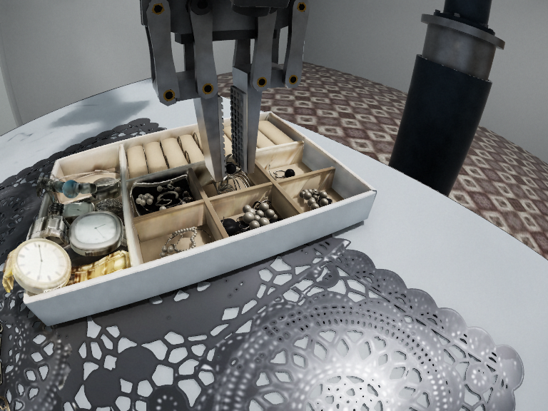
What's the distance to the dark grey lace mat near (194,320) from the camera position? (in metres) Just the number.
0.129
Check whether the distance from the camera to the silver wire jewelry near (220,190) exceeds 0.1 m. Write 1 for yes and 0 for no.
1
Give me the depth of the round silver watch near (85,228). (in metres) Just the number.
0.143
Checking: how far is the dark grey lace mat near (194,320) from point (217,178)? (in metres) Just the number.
0.087
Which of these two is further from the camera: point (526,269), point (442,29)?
point (442,29)
